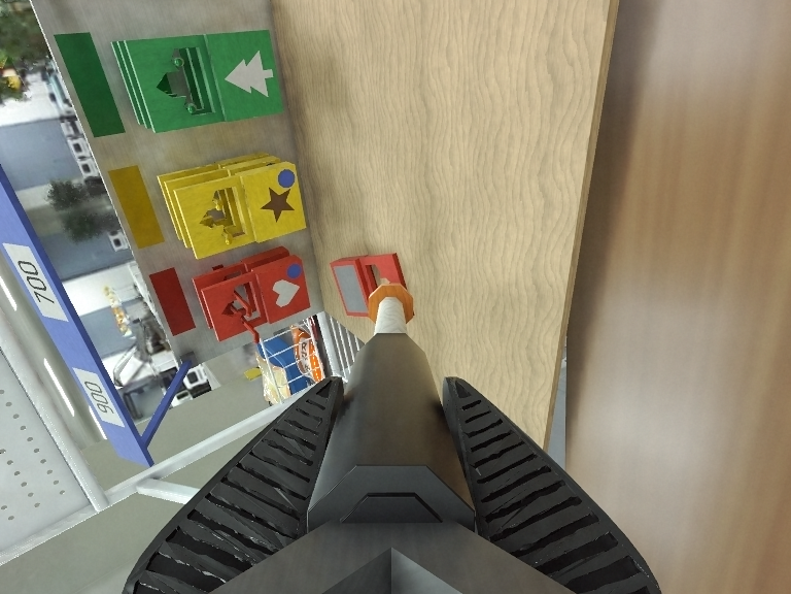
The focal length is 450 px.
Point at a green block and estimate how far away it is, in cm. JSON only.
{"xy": [254, 78], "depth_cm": 38.2}
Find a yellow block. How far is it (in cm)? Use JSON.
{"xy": [274, 192], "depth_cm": 42.7}
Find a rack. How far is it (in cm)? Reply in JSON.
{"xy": [54, 509], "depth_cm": 54.2}
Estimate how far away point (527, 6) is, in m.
0.237
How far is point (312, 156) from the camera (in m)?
0.498
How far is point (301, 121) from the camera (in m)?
0.489
